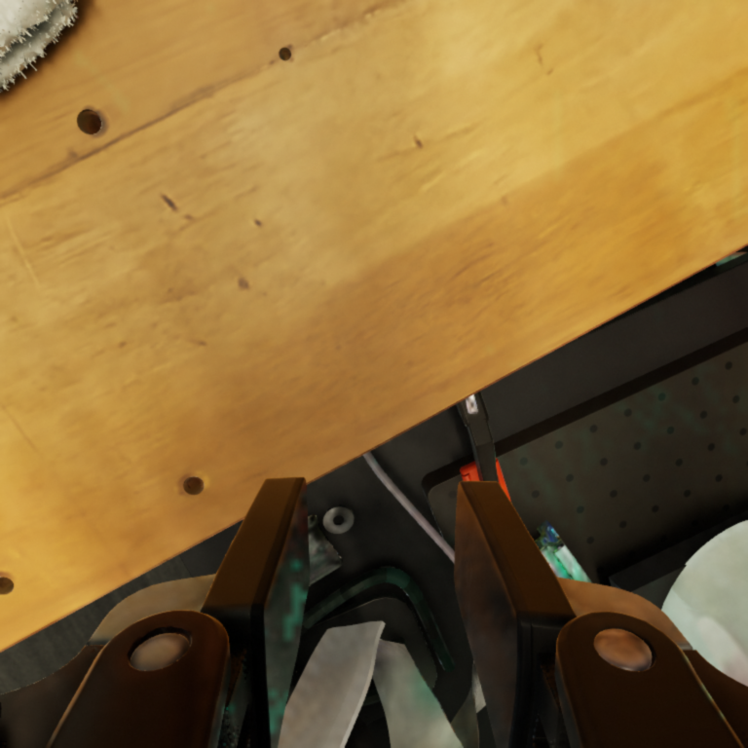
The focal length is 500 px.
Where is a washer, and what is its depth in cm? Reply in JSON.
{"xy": [326, 518], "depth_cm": 31.6}
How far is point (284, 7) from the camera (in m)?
0.168
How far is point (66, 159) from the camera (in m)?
0.167
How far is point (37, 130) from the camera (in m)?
0.164
